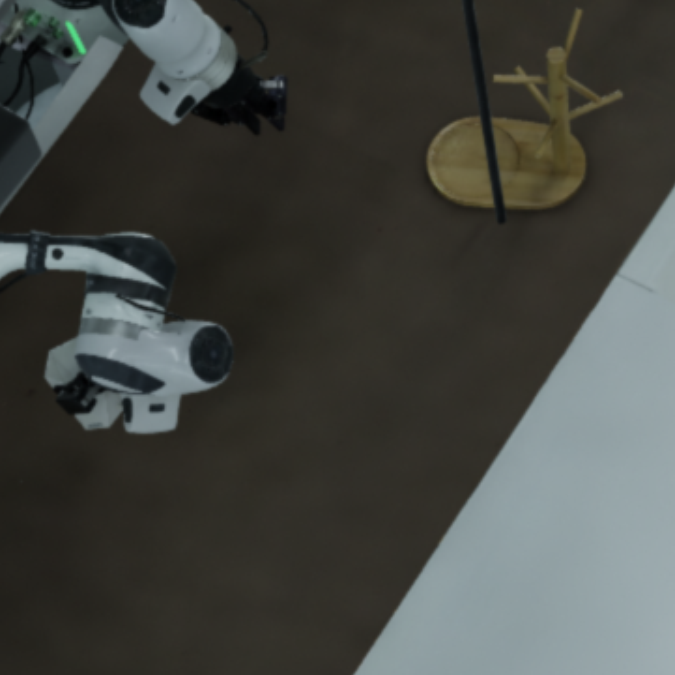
the wooden rack at (548, 159) distance from lens: 12.4 feet.
camera range to the spot at pixel (23, 666): 11.7 feet.
camera depth of the spot at pixel (589, 28): 12.7 feet.
the spot at pixel (260, 156) camera depth: 12.6 feet.
